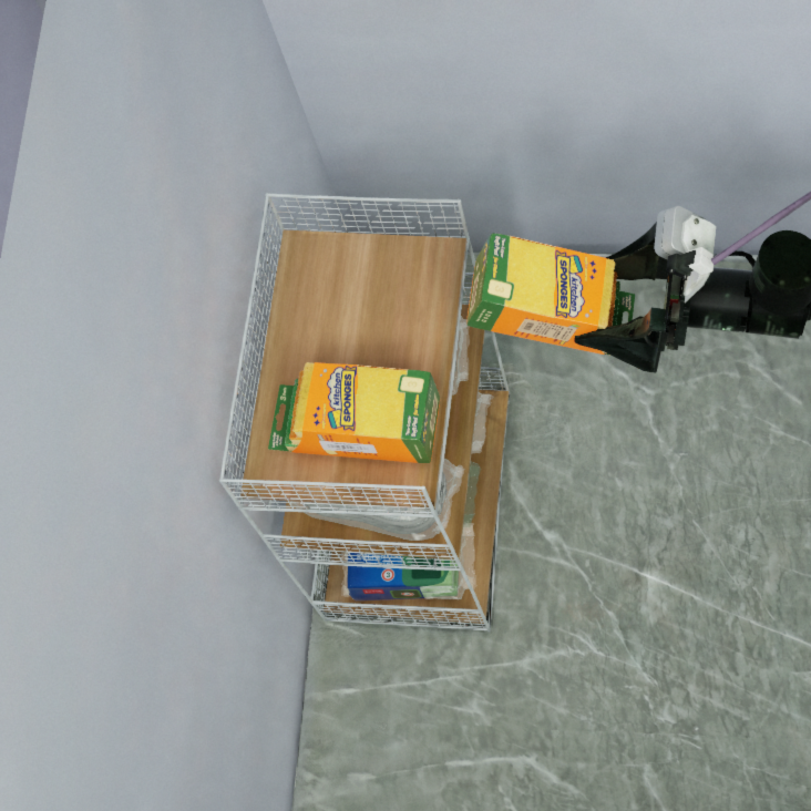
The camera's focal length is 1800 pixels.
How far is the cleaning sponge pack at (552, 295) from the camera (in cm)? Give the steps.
Physical span: about 9.3 cm
Edge pixels: (543, 342), (562, 248)
Apparent span = sqrt((562 - 543)^2 + (342 - 248)^2) = 96 px
Depth = focal length * physical span / apparent span = 1800 * 9.3 / 96 = 174.4 cm
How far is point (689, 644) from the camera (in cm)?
207.0
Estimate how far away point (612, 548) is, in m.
2.118
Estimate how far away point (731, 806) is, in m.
2.000
